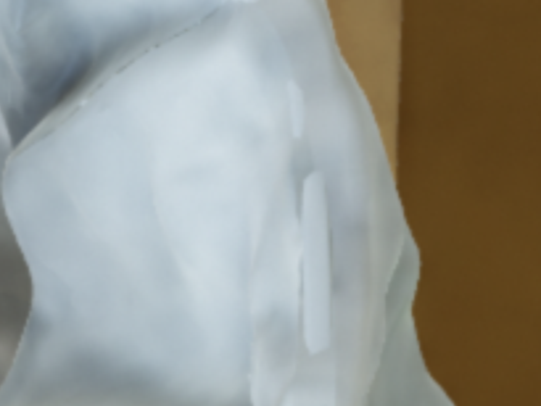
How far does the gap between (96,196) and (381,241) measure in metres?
0.06

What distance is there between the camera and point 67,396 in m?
0.92

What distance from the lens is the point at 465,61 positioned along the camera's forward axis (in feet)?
4.62

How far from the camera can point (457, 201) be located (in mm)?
1398

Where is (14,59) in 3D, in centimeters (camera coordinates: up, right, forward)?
(2.7, -4.7, 91.2)

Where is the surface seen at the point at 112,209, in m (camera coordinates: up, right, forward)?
(-0.001, -0.029, 0.898)

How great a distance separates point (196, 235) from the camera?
0.88 metres

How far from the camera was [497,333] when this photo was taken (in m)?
1.39

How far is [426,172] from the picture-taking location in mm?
1399

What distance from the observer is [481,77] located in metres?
1.41

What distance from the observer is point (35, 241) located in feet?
3.02

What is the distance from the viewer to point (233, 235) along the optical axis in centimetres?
88.2

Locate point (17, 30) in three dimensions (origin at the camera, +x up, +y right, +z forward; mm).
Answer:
(31, -46, 900)
